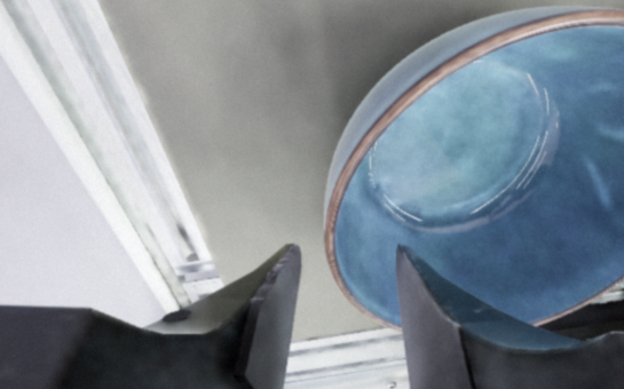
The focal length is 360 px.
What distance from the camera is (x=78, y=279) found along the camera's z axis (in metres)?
0.218

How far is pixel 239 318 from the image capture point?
0.078 m

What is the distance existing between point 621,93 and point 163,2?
18.2cm

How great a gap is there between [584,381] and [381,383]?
323 millimetres

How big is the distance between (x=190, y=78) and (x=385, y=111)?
9.9 cm

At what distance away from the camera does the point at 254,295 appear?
0.296ft

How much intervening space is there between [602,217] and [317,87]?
14.5 cm

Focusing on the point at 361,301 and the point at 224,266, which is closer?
the point at 361,301

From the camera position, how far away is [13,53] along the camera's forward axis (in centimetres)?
18.7

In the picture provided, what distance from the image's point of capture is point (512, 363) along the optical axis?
0.047 metres

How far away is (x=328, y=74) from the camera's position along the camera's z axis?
0.541ft

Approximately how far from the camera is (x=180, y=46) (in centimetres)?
15.5

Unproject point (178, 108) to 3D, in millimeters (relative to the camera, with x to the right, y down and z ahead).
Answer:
(-61, -39, 170)

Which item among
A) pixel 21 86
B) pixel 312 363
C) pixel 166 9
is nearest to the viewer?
pixel 166 9

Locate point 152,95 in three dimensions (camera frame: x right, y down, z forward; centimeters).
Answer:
(-7.1, -4.4, 16.6)

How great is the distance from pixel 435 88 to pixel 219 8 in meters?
0.097

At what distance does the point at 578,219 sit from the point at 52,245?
0.274 meters

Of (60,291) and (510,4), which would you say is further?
(60,291)

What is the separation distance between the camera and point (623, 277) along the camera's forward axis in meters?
0.150

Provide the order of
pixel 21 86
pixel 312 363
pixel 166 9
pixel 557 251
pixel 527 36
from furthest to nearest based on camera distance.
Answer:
pixel 312 363
pixel 21 86
pixel 557 251
pixel 166 9
pixel 527 36

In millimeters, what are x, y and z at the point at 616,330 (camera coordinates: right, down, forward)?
(223, 99, 254)

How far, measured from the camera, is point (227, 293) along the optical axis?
0.091 m

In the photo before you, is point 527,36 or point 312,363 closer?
point 527,36
